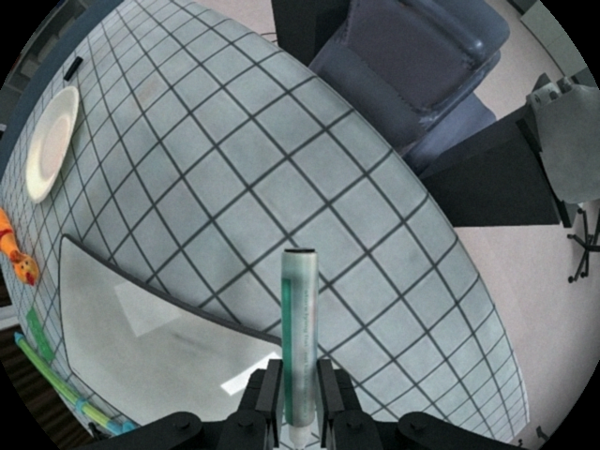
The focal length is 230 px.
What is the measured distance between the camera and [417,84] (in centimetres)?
26.1

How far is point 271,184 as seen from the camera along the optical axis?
16.6 centimetres

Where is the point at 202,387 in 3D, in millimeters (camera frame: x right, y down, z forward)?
(-89, 149, 157)

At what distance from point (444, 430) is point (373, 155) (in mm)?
173

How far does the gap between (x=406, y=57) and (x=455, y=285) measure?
11.75 inches

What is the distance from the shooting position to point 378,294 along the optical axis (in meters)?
0.163

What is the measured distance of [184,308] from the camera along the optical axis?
158 mm

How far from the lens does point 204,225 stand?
0.167 metres

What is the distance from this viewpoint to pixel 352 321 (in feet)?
0.534

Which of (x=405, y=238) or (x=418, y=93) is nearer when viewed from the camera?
(x=405, y=238)

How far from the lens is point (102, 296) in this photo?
161 mm

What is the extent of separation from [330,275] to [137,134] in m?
0.222

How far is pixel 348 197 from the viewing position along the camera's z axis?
165 mm

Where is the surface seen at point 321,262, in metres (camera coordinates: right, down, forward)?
(0.015, 0.028, 0.164)

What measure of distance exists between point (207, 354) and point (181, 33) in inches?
13.47
